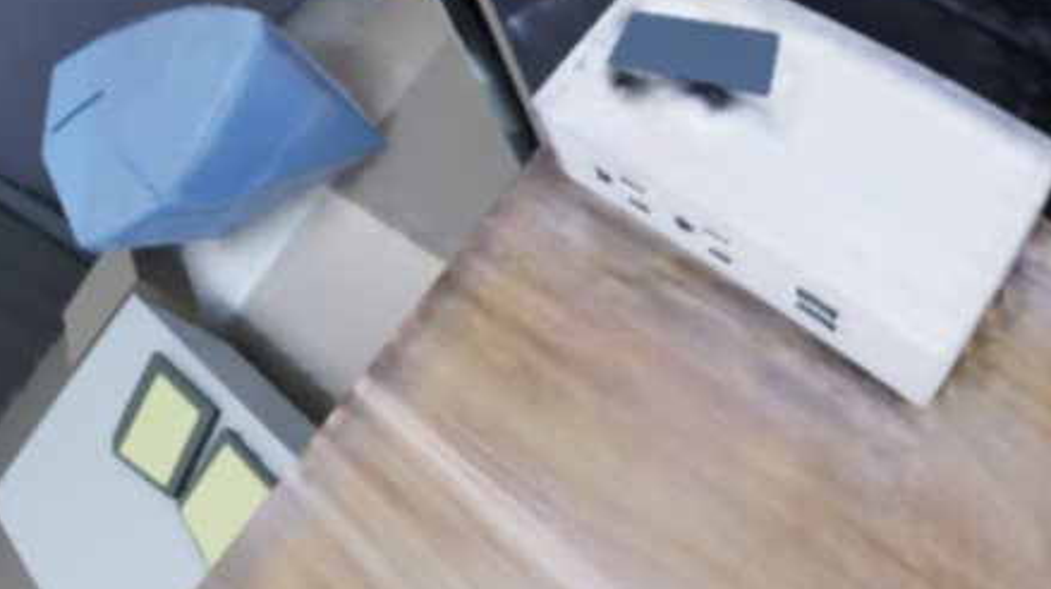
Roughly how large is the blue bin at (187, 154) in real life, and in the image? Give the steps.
True span ≈ 39.6 cm
Edges: (57, 196), (306, 55)
Apparent span = √((306 - 57)² + (196 - 55)²) = 286 px
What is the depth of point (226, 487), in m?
1.03
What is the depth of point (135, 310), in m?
1.22
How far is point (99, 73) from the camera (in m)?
1.21
